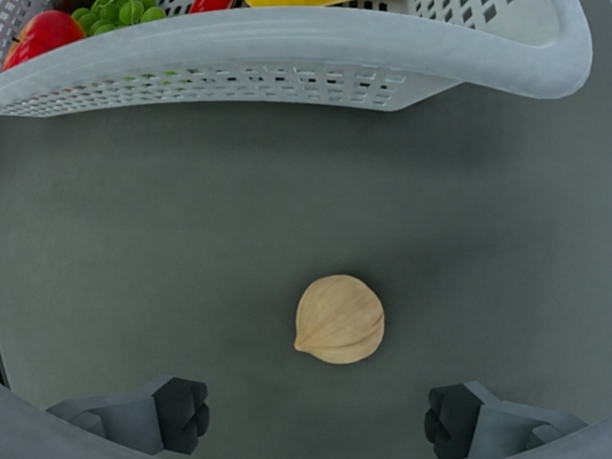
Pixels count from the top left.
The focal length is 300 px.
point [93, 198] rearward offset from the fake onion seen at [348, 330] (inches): 2
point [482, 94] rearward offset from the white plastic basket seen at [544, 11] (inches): 4
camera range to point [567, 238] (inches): 6
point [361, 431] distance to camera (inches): 6
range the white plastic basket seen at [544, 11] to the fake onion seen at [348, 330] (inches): 5
